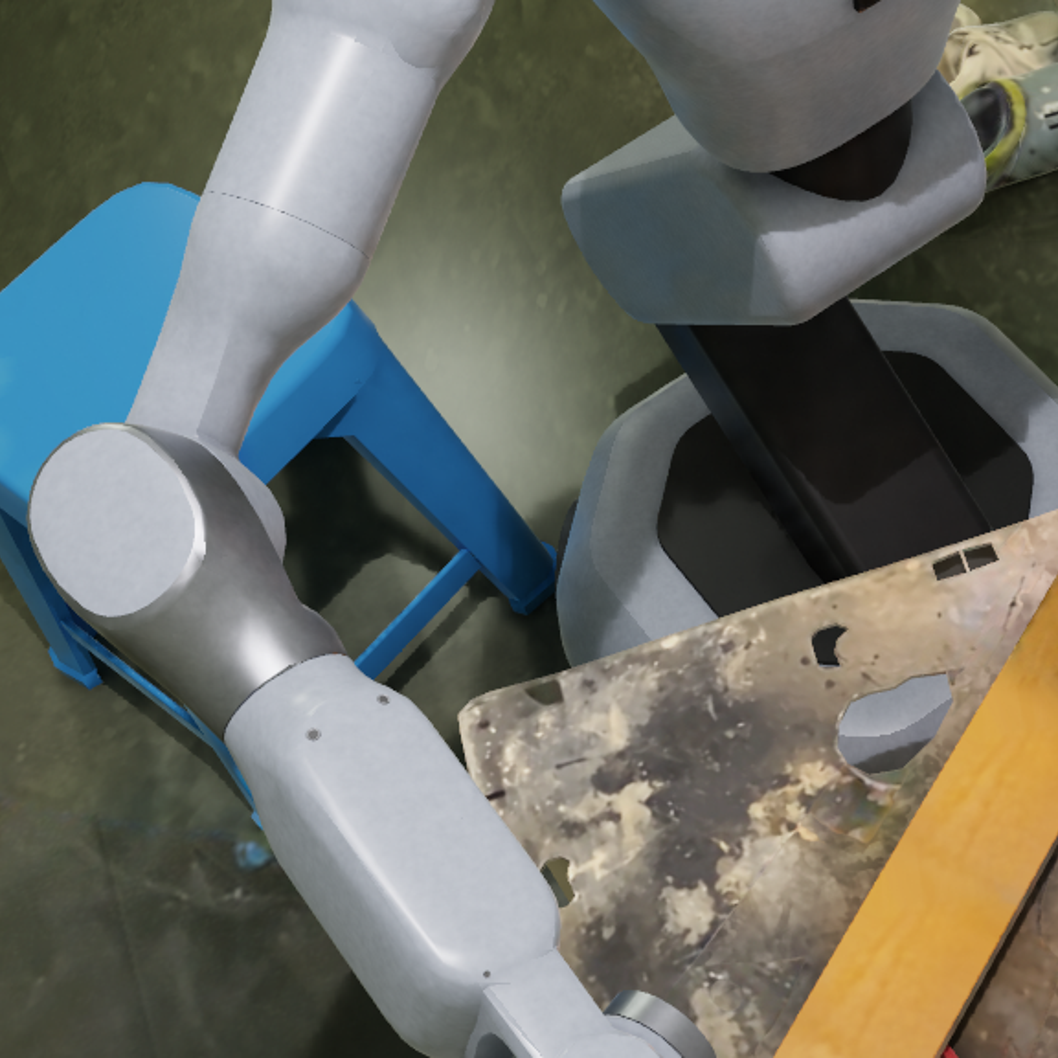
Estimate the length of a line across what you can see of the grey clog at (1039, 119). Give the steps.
Actual size ≈ 11.7 cm
Endpoints: (1027, 72), (1053, 170)
Apparent size = √((1053 − 1027)² + (170 − 72)²) = 101 px
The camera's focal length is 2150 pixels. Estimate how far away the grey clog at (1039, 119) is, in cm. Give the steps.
Distance = focal length × actual size / apparent size = 2150 × 11.7 / 101 = 249.1 cm
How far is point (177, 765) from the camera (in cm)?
225.0
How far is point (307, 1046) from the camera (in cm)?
205.7
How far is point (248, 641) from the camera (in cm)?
98.7
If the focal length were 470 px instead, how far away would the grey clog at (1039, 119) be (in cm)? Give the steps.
Distance = focal length × actual size / apparent size = 470 × 11.7 / 101 = 54.4 cm
